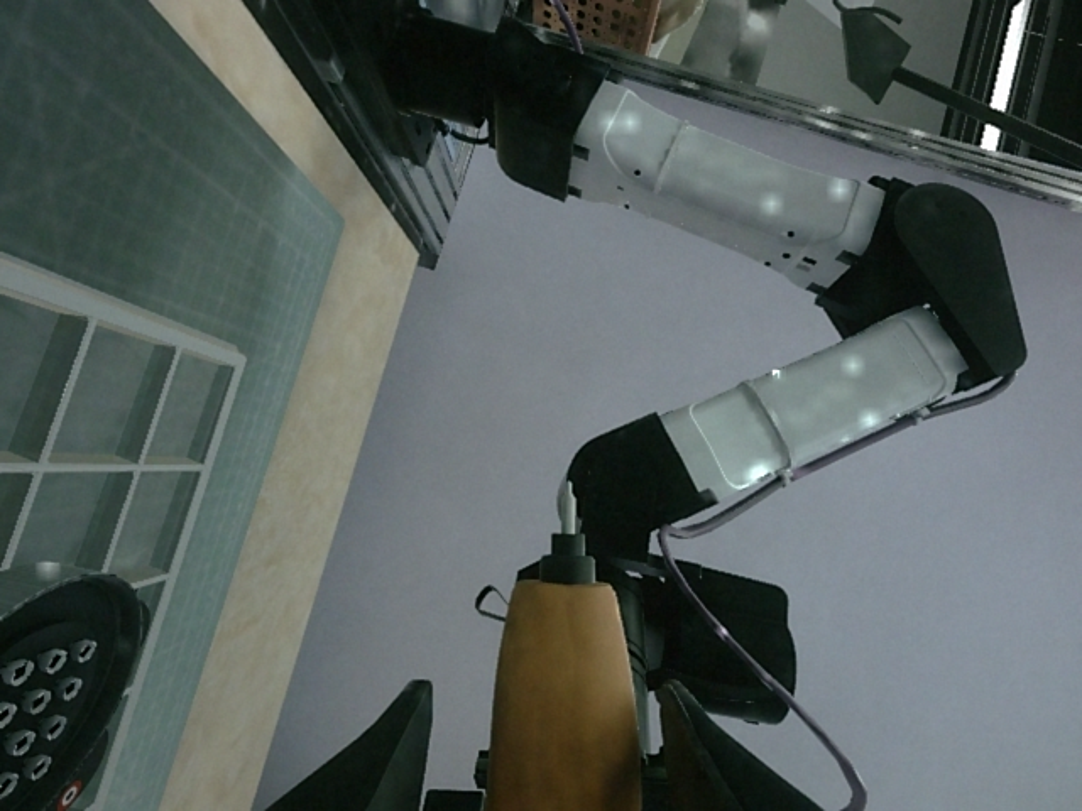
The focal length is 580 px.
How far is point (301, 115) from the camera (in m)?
0.358
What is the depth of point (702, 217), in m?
0.387
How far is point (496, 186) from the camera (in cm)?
73.9
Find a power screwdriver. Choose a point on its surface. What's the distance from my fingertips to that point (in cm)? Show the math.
Where the fingertips would meet: at (545, 728), depth ≈ 16.9 cm
Power screwdriver: at (567, 732), depth ≈ 14.6 cm
Ahead = object depth − fingertip depth = 14.6 − 16.9 = -2.3 cm
Right of the fingertips ≈ 0.5 cm
Down from the fingertips ≈ -1.2 cm
Distance = √(ahead² + right² + down²) = √((-2.3)² + 0.5² + (-1.2)²) = 2.6 cm
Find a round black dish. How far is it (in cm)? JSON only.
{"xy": [98, 717], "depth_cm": 26.6}
